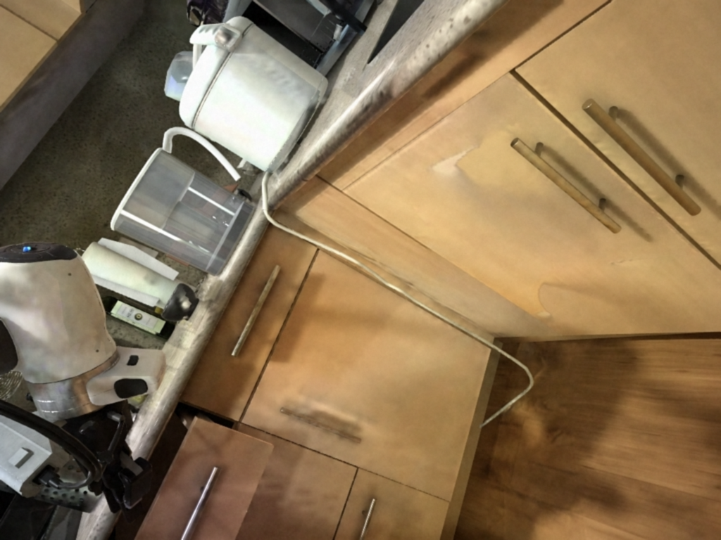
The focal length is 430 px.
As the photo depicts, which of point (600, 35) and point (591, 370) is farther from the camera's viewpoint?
point (591, 370)

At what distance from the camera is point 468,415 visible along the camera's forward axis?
113.8 cm

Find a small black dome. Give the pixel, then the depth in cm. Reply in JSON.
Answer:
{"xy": [180, 296], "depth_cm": 104.4}

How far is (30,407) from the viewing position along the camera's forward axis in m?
1.156

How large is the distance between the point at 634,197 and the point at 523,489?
828 mm

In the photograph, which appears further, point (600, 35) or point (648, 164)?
point (648, 164)

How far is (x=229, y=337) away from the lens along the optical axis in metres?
0.876

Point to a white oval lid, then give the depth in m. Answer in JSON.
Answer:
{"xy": [132, 187], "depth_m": 0.889}

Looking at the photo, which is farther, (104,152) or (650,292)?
(104,152)

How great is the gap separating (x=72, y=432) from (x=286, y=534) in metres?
0.568

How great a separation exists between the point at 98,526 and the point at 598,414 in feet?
3.391

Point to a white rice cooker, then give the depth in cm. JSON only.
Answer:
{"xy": [248, 82], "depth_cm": 83.6}

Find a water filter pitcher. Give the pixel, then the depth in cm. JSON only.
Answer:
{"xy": [177, 227], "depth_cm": 92.5}

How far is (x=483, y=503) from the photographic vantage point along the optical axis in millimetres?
1143

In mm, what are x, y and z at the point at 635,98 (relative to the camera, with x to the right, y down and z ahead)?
(273, -171, 425)

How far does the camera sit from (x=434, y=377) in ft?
3.622

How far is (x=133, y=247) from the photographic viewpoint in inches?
44.13

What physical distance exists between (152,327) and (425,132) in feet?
3.449

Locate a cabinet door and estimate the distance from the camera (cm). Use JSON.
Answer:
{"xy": [419, 388], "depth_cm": 107.8}

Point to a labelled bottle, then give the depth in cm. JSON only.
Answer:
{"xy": [148, 323], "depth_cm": 126.8}

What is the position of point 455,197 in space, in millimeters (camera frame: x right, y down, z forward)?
(152, -116, 683)

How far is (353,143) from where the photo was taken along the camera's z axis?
25.78 inches

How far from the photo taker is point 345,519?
3.055 feet
